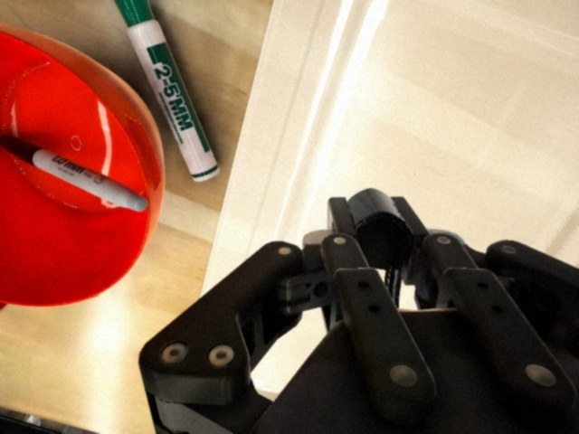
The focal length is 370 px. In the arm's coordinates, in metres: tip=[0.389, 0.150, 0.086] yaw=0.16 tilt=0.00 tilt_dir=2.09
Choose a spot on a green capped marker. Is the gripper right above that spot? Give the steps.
Green capped marker: at (179, 124)
Where the gripper would land: (341, 161)
Offset right in the image ≈ -0.097 m
Offset up in the image ≈ 0.027 m
Image right, in the arm's axes = (cos(yaw), sin(yaw)) = (cos(0.16), sin(0.16)) = (0.987, 0.159)
Image up, in the arm's axes = (-sin(yaw), cos(yaw)) = (-0.159, 0.987)
Move = offset right × image right + offset up × image up = -0.097 × (0.987, 0.159) + 0.027 × (-0.159, 0.987) = (-0.100, 0.011) m
New position = tip + move = (0.389, 0.150) + (-0.100, 0.011) = (0.289, 0.161) m
Length of the move = √((-0.100)² + 0.011²) = 0.101 m
Lined up (within 0.02 m)? 0.101 ≥ 0.02, so no
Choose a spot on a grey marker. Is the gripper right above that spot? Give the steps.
Grey marker: at (90, 176)
Where the gripper would land: (341, 161)
Offset right in the image ≈ -0.129 m
Offset up in the image ≈ 0.013 m, after correcting for the viewing angle (in raw pixels, the point is below the landing spot)
Image right, in the arm's axes = (cos(yaw), sin(yaw)) = (cos(0.16), sin(0.16)) = (0.987, 0.159)
Image up, in the arm's axes = (-sin(yaw), cos(yaw)) = (-0.159, 0.987)
Move = offset right × image right + offset up × image up = -0.129 × (0.987, 0.159) + 0.013 × (-0.159, 0.987) = (-0.129, -0.008) m
New position = tip + move = (0.389, 0.150) + (-0.129, -0.008) = (0.260, 0.142) m
Length of the move = √((-0.129)² + (-0.008)²) = 0.129 m
Lined up (within 0.02 m)? 0.129 ≥ 0.02, so no
